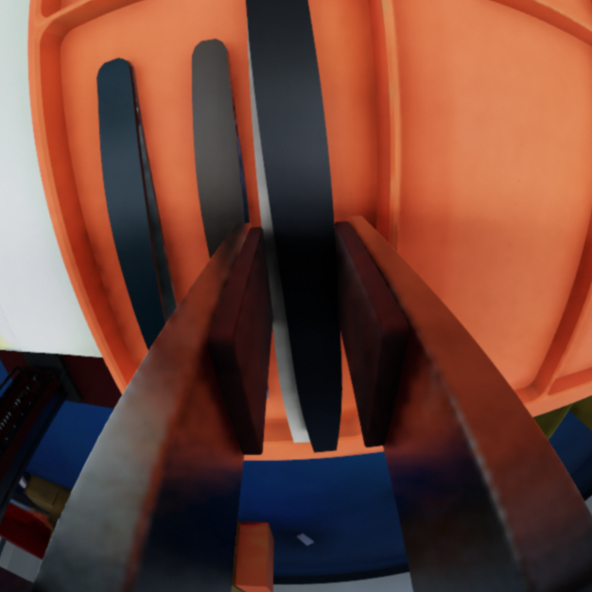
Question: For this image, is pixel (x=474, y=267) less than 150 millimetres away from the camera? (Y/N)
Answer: Y

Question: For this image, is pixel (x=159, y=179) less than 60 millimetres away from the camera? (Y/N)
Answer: N

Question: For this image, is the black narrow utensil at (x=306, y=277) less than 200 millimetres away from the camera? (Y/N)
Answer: Y

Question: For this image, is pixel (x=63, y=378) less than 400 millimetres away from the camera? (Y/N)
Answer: N

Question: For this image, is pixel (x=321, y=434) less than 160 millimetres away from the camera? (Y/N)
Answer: Y

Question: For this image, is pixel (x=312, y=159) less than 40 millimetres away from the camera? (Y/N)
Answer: N

